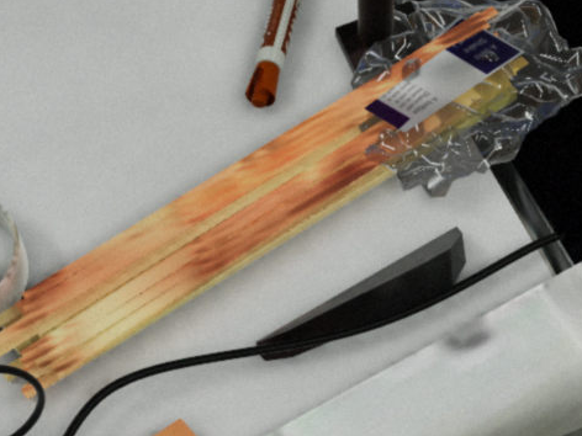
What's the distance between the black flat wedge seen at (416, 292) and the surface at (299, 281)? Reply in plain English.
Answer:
Straight line: 6.8 cm.
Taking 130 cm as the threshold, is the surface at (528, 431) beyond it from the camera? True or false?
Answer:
false
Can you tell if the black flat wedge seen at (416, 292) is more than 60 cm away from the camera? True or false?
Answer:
true
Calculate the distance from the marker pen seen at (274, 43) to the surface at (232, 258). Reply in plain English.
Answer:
They're about 16.3 cm apart.
